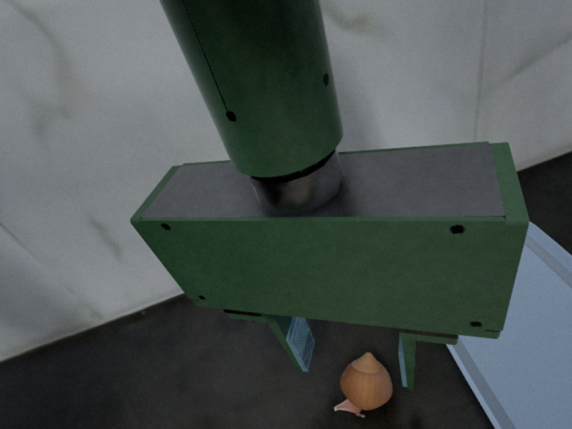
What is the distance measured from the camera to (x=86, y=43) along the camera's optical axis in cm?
24.6

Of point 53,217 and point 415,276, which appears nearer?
point 415,276

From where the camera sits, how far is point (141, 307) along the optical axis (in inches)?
16.18

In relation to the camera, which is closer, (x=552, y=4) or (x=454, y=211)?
(x=454, y=211)

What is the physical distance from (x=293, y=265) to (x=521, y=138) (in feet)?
1.186

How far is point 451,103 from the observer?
34.1cm

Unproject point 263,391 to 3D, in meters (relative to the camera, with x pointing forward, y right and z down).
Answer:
(0.305, -0.019, 0.152)

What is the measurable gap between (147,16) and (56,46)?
0.065 m

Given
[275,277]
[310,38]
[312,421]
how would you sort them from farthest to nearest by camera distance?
[312,421]
[275,277]
[310,38]

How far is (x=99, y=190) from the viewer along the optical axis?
312mm

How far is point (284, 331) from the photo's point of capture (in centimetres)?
22.5

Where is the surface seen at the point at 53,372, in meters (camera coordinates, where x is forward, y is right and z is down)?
(0.381, -0.248, 0.168)

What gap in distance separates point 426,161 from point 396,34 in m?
0.203

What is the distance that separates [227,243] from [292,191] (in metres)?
0.044

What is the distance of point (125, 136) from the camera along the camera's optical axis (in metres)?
0.290

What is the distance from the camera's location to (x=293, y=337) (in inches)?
9.00

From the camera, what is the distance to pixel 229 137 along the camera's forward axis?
11.4 cm
